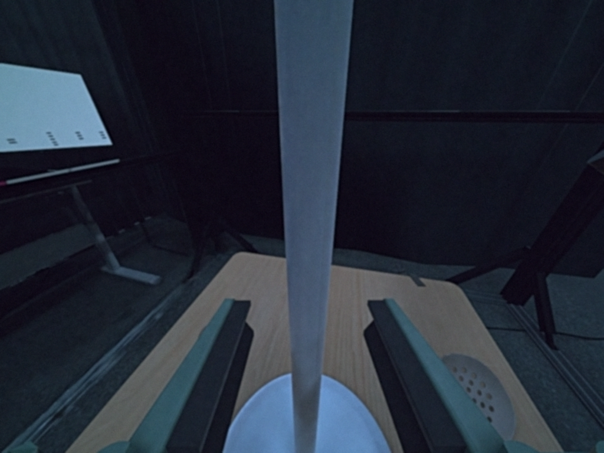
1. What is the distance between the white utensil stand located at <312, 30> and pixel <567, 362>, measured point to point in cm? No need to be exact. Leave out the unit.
158
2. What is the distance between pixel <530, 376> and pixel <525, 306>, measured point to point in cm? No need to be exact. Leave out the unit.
49
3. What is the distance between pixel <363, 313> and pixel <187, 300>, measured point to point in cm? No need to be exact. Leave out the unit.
116
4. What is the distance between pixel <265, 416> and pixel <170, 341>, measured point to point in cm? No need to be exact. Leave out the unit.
22
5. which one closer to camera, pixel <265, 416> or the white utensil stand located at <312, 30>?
white utensil stand located at <312, 30>
